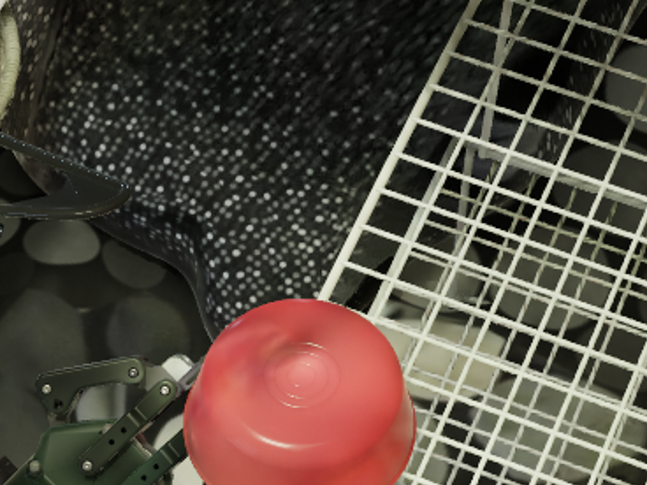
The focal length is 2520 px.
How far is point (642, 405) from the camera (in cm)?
171.2
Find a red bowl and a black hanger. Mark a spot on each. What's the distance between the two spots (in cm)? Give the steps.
Red bowl: at (262, 389), depth ~ 124.6 cm
Black hanger: at (106, 194), depth ~ 136.6 cm
Difference in the image plane ~ 13.5 cm
Depth difference = 136.6 - 124.6 = 12.0 cm
Straight-line distance = sqrt(difference in the image plane**2 + depth difference**2) = sqrt(13.5**2 + 12.0**2) = 18.1 cm
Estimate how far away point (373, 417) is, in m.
1.23
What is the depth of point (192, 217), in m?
1.66
